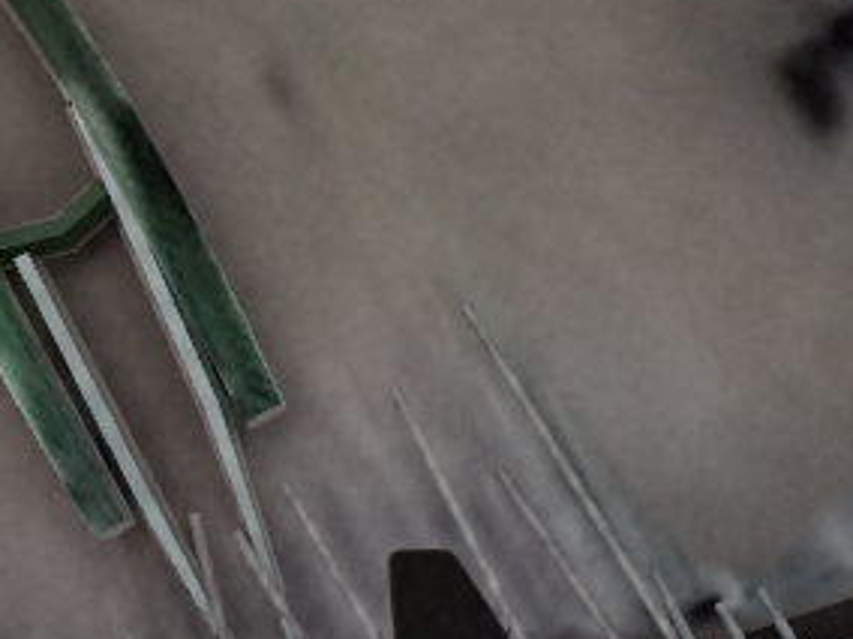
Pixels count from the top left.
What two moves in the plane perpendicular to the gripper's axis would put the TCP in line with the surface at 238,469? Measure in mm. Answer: To line the gripper up with the surface at 238,469 in its own frame, it should move 4 millimeters to the right and 16 millimeters down.
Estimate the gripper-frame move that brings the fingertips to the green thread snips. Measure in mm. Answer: Move the gripper 7 millimeters to the left, 8 millimeters up and 49 millimeters forward.
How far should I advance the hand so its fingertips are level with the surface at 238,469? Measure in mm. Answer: About 31 millimeters.
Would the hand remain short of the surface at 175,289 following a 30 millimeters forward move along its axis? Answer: yes
